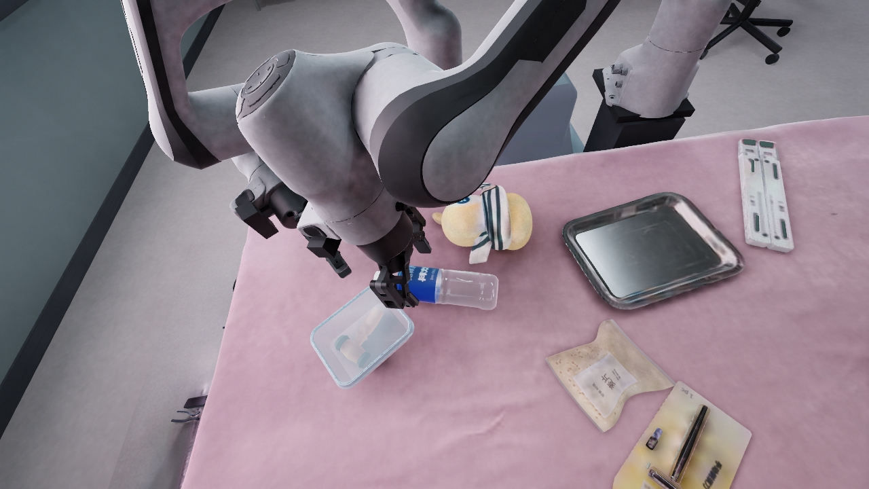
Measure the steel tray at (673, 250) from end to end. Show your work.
Physical size: about 25.9 cm
Edges: (583, 271), (716, 226)
Size in the image = sqrt((716 - 583)^2 + (271 - 226)^2) = 140 px
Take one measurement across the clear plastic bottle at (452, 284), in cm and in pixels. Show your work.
Physical size: about 5.7 cm
Edges: (450, 304), (454, 270)
Size in the image = sqrt((454 - 450)^2 + (304 - 270)^2) = 34 px
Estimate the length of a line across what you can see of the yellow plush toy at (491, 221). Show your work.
Physical size: about 14.6 cm
Edges: (455, 243), (525, 201)
Size in the image = sqrt((525 - 455)^2 + (243 - 201)^2) = 82 px
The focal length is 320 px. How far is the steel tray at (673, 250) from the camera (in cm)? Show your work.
Distance from the camera = focal length * physical size / size in the image = 320 * 25.9 / 140 = 59.2 cm
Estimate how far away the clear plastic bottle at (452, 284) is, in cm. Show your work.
Distance from the camera = focal length * physical size / size in the image = 320 * 5.7 / 34 = 53.6 cm
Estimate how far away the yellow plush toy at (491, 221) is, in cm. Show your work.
Distance from the camera = focal length * physical size / size in the image = 320 * 14.6 / 82 = 57.0 cm
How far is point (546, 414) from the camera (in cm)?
45.7
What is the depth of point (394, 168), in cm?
22.3
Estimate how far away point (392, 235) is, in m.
0.371
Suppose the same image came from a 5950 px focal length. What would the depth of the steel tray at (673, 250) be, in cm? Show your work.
Distance from the camera = focal length * physical size / size in the image = 5950 * 25.9 / 140 = 1100.8 cm
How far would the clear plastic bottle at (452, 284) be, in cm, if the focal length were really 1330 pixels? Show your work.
Distance from the camera = focal length * physical size / size in the image = 1330 * 5.7 / 34 = 223.0 cm
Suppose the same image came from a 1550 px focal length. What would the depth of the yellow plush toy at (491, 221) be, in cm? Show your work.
Distance from the camera = focal length * physical size / size in the image = 1550 * 14.6 / 82 = 276.0 cm
